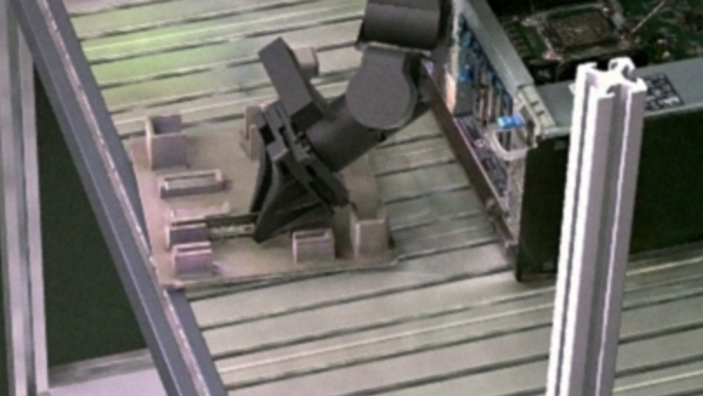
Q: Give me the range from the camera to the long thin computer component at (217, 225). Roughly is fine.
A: The distance between the lens and the long thin computer component at (217, 225) is 2.9m.
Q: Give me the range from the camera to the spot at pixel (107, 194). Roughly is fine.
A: The distance between the lens and the spot at pixel (107, 194) is 2.9m.
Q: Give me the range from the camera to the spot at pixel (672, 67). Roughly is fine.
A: The distance between the lens and the spot at pixel (672, 67) is 2.8m.
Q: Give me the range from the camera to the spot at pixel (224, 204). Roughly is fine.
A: The distance between the lens and the spot at pixel (224, 204) is 2.9m.
